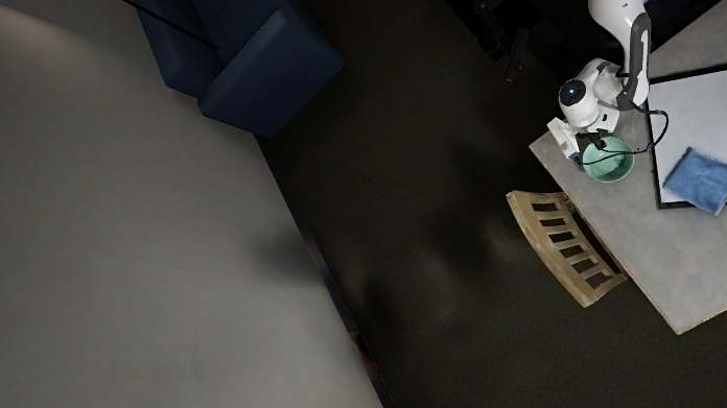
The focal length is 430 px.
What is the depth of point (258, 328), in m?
2.026
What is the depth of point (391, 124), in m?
2.766
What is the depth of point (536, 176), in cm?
227.7
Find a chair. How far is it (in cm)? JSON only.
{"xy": [530, 229], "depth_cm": 137.8}
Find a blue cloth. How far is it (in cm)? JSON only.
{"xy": [699, 188], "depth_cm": 126.8}
